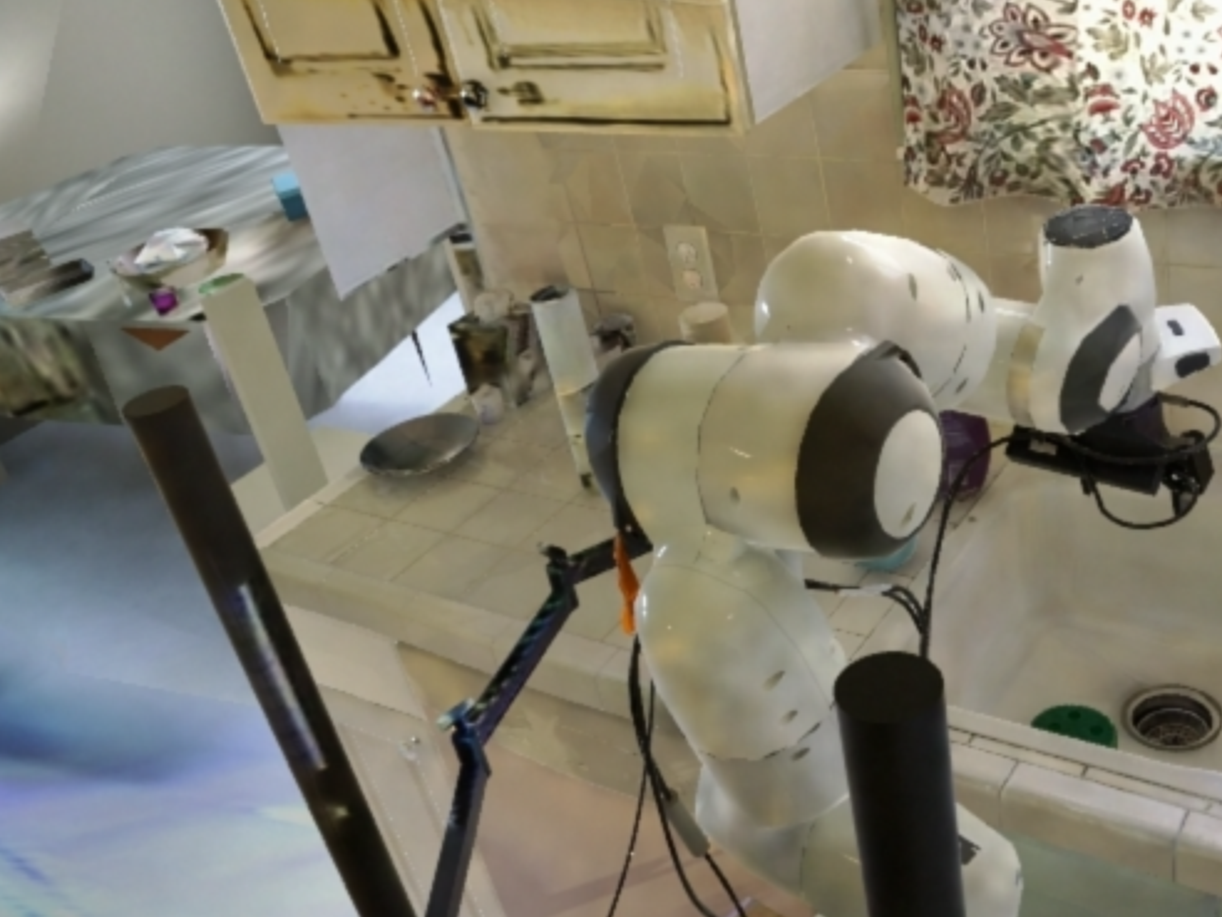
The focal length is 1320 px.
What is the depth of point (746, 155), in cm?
172.7
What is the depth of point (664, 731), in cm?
143.4
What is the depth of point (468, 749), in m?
1.248
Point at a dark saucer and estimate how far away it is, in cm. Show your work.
Position in the image: (396, 443)
Edge pixels: (360, 464), (478, 425)
Size in the image = sqrt((478 - 360)^2 + (464 - 425)^2) = 124 px
True size: about 17.8 cm
Depth = focal length * true size / size in the image = 1320 * 17.8 / 124 = 189.5 cm
